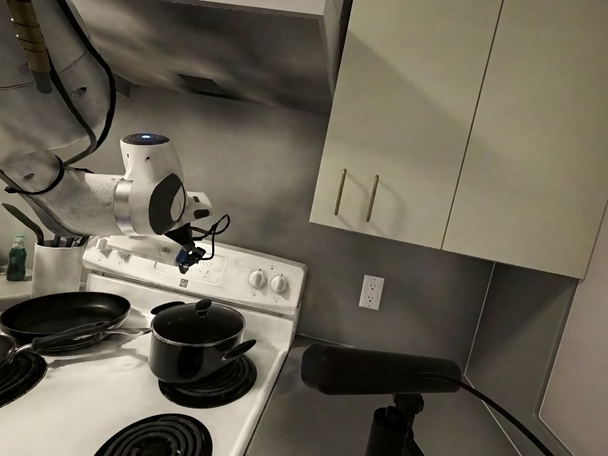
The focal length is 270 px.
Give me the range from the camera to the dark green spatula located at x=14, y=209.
Estimated at 91.9cm.
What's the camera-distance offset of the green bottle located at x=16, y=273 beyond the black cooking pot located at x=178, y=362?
40.8cm more distance.
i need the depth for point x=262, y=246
It's about 97.2cm away.
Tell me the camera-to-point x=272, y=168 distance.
It's about 94.4cm away.
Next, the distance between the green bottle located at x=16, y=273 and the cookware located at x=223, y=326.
Close to 89.3cm.
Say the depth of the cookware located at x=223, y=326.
About 69.4cm from the camera.
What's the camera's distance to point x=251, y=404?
It's roughly 63.3cm from the lens.
